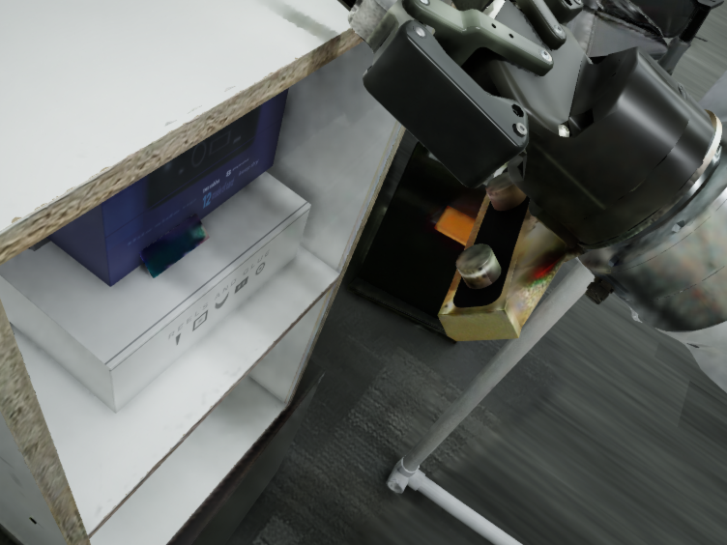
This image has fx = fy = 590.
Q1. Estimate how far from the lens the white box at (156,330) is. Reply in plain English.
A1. 39.4 centimeters, roughly.

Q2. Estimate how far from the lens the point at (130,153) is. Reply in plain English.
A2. 17.7 centimeters, roughly.

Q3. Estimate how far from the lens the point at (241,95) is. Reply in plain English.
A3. 20.8 centimeters, roughly.

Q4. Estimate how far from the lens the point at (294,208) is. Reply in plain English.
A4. 49.1 centimeters, roughly.

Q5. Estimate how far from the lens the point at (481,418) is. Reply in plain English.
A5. 143.3 centimeters, roughly.

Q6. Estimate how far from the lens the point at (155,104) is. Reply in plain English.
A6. 19.2 centimeters, roughly.

